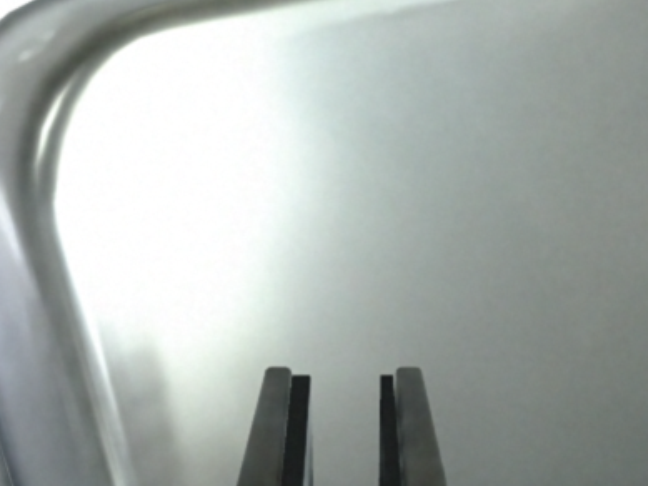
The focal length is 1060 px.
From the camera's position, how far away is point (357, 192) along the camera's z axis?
0.253 m

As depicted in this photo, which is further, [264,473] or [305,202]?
[305,202]

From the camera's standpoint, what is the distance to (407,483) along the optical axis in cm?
13.7

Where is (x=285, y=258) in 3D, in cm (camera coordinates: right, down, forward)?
(-0.9, 0.4, 24.6)

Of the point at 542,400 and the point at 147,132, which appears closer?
the point at 147,132

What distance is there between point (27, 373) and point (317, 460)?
7.2 centimetres

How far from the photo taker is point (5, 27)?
0.885 ft

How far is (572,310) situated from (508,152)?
0.049 metres

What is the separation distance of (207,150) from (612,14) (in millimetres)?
122

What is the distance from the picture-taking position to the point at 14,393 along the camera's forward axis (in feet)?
0.862

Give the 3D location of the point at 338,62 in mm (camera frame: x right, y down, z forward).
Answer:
(4, -42, 248)

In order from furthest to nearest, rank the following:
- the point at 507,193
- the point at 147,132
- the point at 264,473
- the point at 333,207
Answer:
the point at 507,193 → the point at 333,207 → the point at 147,132 → the point at 264,473

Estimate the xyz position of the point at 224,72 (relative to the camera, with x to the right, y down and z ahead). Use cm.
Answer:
(-2.2, -3.8, 23.6)

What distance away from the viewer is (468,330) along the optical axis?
272 millimetres

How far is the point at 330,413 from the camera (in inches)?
10.08

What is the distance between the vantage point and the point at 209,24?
23.4 centimetres

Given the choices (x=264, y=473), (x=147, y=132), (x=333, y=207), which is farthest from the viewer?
(x=333, y=207)

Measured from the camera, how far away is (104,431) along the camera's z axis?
23.3cm

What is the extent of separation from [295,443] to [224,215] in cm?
9.9

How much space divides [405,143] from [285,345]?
57 mm

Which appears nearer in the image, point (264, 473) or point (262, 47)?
point (264, 473)

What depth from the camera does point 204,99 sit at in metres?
0.234

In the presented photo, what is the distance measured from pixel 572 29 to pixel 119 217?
0.131m
